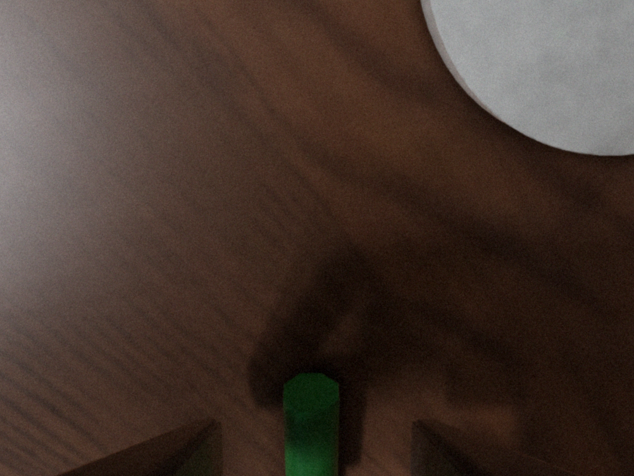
Input: Range to point (438,450)? Answer in centimetres.
Output: Roughly 10.6 centimeters
Input: Distance of point (19,252) from the lens? Answer in centimetres.
Output: Roughly 13.3 centimeters
Input: Guess how far the green cylinder at (305,426) is from the lens. Answer in centimetres.
Output: Roughly 13.4 centimeters
Input: For this image, determine the depth of point (209,435). Answer in centimetres.
Output: Roughly 12.0 centimeters
Input: point (362,396) vs point (260,82), which is further away
Output: Point (362,396)
Input: Report the depth value at point (33,325). Answer in centimetres.
Output: Roughly 14.1 centimeters
